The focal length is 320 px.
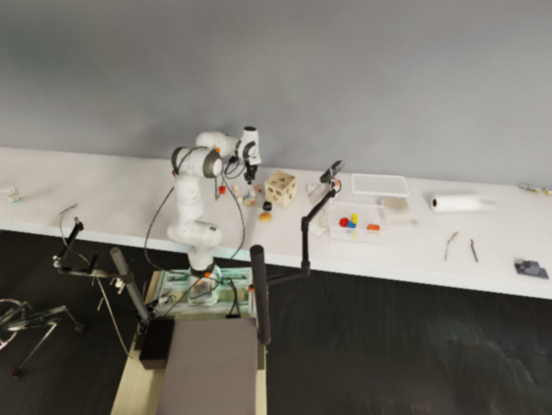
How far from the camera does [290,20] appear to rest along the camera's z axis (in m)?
1.628

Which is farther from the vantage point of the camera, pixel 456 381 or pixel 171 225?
pixel 456 381

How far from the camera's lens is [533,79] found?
1.637 meters

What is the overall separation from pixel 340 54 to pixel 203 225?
114.0 cm

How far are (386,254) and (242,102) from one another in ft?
3.964

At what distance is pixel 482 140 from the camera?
188.5cm

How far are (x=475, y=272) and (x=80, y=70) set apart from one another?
2525mm

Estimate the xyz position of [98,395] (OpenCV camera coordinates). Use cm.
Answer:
(-119.5, 125.5, 217.3)

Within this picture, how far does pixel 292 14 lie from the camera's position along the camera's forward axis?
1.610 metres

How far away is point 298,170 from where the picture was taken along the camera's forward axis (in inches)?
87.65

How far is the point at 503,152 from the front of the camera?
6.288ft

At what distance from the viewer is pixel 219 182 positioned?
2.145 metres

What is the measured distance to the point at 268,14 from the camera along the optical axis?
1626 mm

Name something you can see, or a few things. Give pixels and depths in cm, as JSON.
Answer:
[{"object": "paper towel roll", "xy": [465, 201], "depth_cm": 182.1}, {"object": "wooden shape sorter box", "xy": [288, 181], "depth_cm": 192.6}, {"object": "clear tub lid", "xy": [384, 188], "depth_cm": 205.3}, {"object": "clear plastic bin", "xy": [377, 216], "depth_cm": 179.9}]

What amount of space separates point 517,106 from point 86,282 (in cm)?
338.6

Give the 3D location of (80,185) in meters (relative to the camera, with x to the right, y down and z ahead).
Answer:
(-1.329, -0.148, 2.156)

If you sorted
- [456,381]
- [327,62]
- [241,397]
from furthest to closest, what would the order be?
[456,381]
[327,62]
[241,397]

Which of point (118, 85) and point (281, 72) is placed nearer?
point (281, 72)
